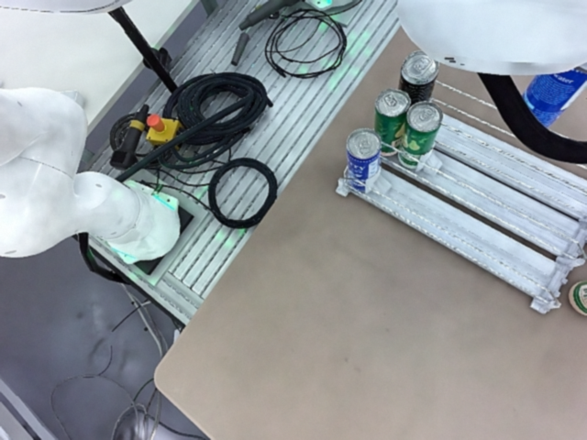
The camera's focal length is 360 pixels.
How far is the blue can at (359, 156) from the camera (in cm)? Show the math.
Real span ~ 4.9 cm
Opposite edges: (346, 156), (379, 156)
Span in the image = 379 - 346 = 33 px
Distance from the camera = focal length * real span / span in the image = 360 * 4.9 / 33 = 53.5 cm
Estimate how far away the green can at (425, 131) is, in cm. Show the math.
Real span ~ 5.1 cm
Opposite edges: (404, 124), (437, 135)
Span in the image = sqrt((437 - 404)**2 + (135 - 124)**2) = 35 px
Distance from the camera = focal length * real span / span in the image = 360 * 5.1 / 35 = 52.5 cm
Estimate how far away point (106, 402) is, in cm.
152.8
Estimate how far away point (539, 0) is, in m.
0.156
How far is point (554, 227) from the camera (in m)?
0.577
